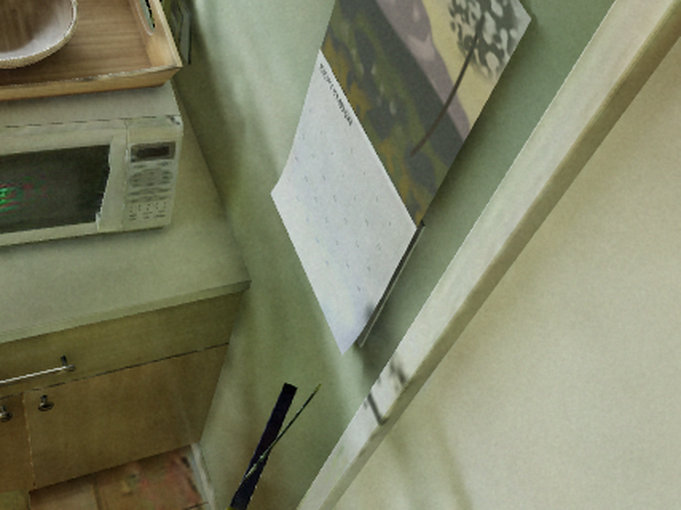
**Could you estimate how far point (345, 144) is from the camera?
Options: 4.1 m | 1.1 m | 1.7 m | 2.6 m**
1.1 m

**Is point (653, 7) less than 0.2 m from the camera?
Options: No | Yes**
No

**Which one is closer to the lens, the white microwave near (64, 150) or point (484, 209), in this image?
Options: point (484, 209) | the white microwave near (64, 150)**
point (484, 209)

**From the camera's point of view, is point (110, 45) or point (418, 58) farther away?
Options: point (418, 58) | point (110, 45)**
point (110, 45)

